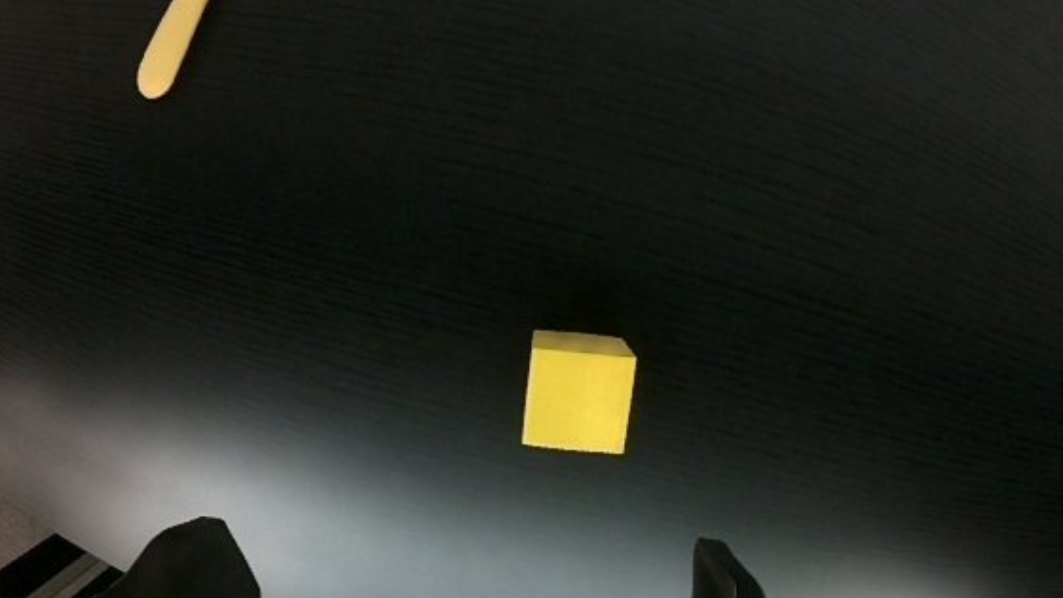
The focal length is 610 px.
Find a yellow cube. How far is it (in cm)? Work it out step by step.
Pixel: (560, 363)
Endpoints: (527, 386), (632, 397)
Span in the image = √((632 − 527)² + (397 − 386)²) = 106 px
Real span ≈ 3.4 cm
Distance = focal length × real span ÷ span in the image = 610 × 3.4 ÷ 106 = 19.6 cm
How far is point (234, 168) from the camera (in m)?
0.22
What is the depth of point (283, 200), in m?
0.22
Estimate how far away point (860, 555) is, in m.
0.24
